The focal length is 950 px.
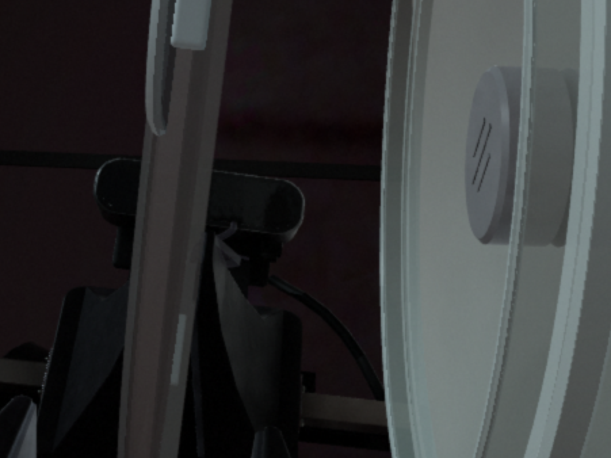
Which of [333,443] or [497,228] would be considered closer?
[497,228]

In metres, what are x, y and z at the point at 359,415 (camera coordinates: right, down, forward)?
(0.018, 0.061, 0.316)

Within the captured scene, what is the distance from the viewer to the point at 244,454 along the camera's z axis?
282mm

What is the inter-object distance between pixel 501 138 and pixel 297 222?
20.2cm

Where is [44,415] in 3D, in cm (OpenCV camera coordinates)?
(-8.0, 5.7, 28.8)

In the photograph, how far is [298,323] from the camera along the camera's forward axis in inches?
12.71

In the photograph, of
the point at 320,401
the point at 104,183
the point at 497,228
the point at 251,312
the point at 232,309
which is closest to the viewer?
the point at 497,228

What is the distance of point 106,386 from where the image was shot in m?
0.267

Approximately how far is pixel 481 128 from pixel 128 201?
203 mm

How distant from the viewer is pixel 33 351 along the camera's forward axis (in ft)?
1.310

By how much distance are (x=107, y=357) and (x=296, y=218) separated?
10.7 centimetres

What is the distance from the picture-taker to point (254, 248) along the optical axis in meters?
0.375

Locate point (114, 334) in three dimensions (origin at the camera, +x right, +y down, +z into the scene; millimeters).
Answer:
(-55, 31, 274)

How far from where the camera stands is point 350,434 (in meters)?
0.320

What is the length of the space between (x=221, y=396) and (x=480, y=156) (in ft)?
0.420

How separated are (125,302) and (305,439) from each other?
0.088 meters

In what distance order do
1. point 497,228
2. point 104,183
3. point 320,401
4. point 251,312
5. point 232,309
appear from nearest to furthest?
1. point 497,228
2. point 232,309
3. point 251,312
4. point 320,401
5. point 104,183

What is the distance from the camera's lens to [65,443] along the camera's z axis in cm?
27.9

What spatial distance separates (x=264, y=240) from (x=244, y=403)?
4.02 inches

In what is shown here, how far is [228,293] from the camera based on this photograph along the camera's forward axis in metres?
0.268

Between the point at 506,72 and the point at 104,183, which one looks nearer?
the point at 506,72

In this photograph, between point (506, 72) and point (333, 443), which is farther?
point (333, 443)

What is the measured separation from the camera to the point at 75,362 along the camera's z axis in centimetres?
29.6
